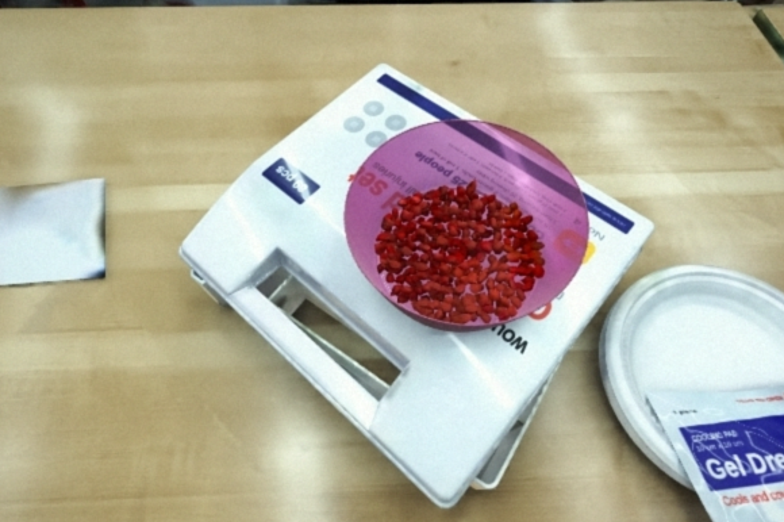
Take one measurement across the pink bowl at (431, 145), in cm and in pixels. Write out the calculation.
Physical size ≈ 12.1 cm
Edges: (386, 142), (548, 304)
Size in the image = sqrt((548 - 386)^2 + (304 - 142)^2) = 229 px
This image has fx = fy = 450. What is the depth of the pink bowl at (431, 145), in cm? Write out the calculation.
Depth = focal length * physical size / size in the image = 450 * 12.1 / 229 = 23.8 cm
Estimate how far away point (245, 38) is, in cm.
48.4
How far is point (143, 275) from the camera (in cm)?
34.0
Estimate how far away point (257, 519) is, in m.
0.262
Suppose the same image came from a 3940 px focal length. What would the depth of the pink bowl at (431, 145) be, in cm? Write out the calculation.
Depth = focal length * physical size / size in the image = 3940 * 12.1 / 229 = 208.2 cm
